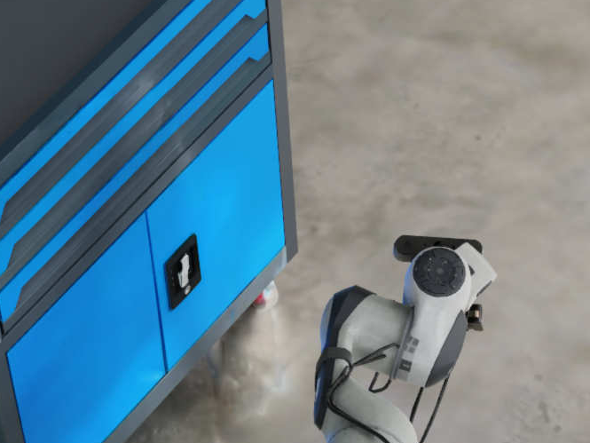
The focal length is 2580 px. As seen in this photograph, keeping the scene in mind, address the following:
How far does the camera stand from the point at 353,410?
3.189 meters

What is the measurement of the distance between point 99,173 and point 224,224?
484mm

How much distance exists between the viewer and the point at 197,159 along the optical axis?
4301 millimetres

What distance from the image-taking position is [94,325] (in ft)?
13.926

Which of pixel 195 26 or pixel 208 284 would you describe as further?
pixel 208 284

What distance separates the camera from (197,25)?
4114mm

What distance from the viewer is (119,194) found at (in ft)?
13.587

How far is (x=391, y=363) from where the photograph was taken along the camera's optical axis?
335.9 centimetres

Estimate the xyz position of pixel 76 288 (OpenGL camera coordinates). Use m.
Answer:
(-0.350, -0.107, -4.139)

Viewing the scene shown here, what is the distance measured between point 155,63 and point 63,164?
0.241 metres

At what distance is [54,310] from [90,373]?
0.759 ft

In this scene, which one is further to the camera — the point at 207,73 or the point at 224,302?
the point at 224,302

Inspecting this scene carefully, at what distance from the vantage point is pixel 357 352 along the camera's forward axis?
11.031 ft

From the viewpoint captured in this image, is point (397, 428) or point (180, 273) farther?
point (180, 273)

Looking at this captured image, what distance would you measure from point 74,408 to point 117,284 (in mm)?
231

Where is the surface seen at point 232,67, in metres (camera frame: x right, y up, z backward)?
(-0.104, 0.253, -4.266)

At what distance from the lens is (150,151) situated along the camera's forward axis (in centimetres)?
415.2

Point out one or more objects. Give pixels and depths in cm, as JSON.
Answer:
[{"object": "plain blue cabinet door", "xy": [66, 402], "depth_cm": 427.7}, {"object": "blue drawer", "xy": [152, 152], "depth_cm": 415.8}]
